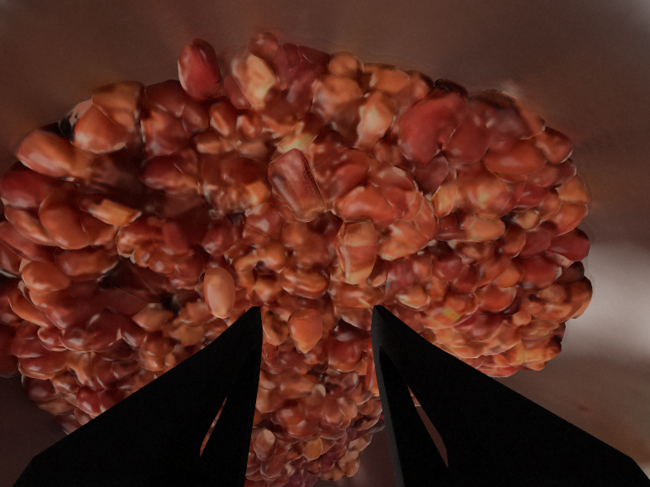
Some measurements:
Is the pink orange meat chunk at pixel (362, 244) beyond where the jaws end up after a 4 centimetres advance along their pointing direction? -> Yes
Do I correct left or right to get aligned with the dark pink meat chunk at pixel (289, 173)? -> Left
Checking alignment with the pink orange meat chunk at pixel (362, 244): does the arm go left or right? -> Right
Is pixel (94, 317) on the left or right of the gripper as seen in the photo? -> Left
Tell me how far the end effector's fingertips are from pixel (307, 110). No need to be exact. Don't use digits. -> Eleven centimetres
